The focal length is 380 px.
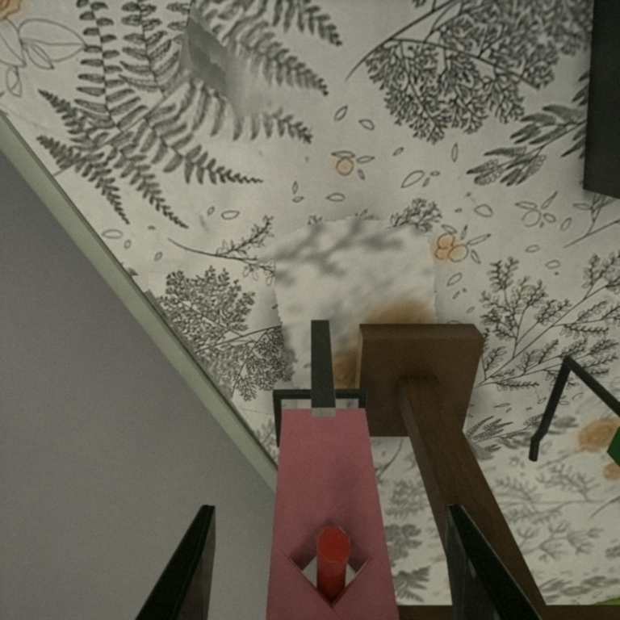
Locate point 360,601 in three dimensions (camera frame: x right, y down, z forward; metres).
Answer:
(0.010, 0.058, 0.076)

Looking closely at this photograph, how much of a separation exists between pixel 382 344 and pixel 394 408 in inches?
1.76

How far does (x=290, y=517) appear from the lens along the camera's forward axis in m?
0.091

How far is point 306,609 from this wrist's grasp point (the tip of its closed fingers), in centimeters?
1.3

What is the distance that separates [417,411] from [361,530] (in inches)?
4.12

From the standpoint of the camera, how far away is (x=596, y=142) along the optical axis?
16.4 cm

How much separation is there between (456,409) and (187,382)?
0.579 feet

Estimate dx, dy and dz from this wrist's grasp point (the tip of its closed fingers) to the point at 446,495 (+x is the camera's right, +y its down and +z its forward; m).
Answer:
(0.047, 0.013, 0.058)

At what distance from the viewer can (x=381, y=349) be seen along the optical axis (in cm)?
20.2

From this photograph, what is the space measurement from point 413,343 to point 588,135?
121 mm

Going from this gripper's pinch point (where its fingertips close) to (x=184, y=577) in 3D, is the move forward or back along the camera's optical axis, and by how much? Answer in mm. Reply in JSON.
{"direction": "back", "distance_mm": 21}

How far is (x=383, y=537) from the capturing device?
3.43 inches

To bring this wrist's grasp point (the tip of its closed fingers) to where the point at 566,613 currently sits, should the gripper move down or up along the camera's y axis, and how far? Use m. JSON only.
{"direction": "down", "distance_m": 0.030}

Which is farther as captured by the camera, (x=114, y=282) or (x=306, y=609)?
(x=114, y=282)

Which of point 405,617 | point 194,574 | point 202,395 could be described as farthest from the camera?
point 202,395

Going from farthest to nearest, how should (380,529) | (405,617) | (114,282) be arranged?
(114,282)
(405,617)
(380,529)

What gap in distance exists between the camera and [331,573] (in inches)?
2.92

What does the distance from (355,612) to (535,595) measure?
0.075 m

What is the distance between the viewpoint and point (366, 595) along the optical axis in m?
0.077

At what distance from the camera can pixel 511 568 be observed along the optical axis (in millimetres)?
121

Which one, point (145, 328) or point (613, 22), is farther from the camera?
point (145, 328)

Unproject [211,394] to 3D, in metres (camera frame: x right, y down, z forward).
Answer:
(-0.070, 0.060, 0.272)

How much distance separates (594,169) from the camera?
0.554ft

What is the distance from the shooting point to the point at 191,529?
0.076 metres

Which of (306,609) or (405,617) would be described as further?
(405,617)

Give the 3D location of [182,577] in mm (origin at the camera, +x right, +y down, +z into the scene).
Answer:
(-22, 46, 65)
